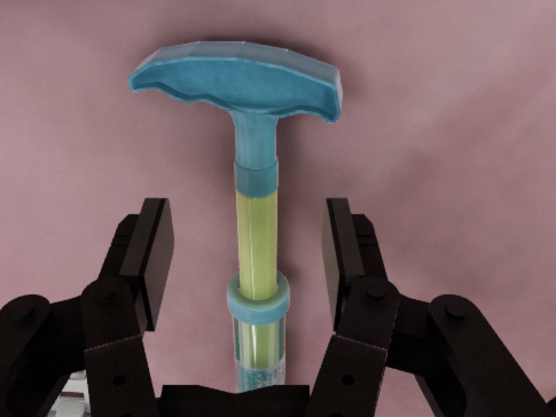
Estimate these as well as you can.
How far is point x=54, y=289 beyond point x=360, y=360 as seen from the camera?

16.3 centimetres

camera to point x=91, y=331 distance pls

12.2 centimetres

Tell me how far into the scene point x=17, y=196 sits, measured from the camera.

24.0 centimetres

